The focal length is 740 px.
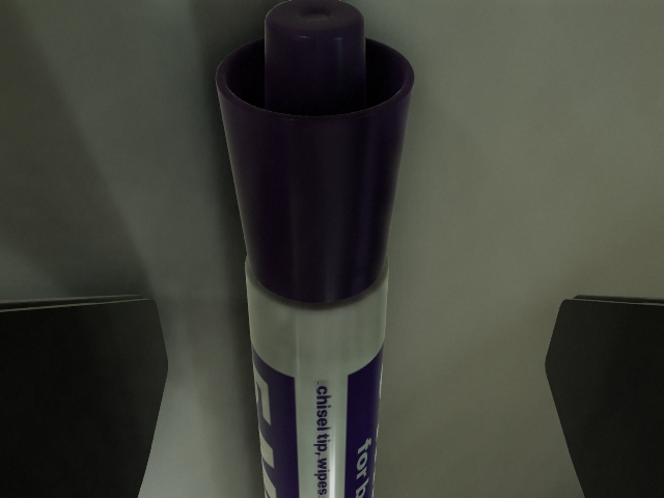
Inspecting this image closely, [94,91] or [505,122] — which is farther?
[505,122]

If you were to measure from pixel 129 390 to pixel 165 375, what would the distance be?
0.053 feet

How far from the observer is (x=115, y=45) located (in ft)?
0.222

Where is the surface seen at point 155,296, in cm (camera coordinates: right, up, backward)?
(-2.1, -0.6, -8.6)

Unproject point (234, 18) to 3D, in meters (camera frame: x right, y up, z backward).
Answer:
(-0.009, 0.023, -0.072)

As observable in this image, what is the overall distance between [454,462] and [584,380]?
0.082m

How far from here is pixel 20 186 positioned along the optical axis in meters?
0.070

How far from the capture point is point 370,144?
0.214ft

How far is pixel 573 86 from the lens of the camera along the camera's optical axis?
105 millimetres

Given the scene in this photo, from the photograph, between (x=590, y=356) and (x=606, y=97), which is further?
(x=606, y=97)

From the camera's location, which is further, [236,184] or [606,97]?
[606,97]

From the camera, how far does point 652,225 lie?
0.140 m

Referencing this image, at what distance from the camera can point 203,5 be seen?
7.0 centimetres

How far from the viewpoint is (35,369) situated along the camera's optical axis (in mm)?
51

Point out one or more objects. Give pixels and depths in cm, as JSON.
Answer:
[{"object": "marker", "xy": [319, 353], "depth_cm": 8.1}]

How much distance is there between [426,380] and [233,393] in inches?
1.55

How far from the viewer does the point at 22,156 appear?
0.069 metres

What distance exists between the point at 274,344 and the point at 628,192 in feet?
0.253
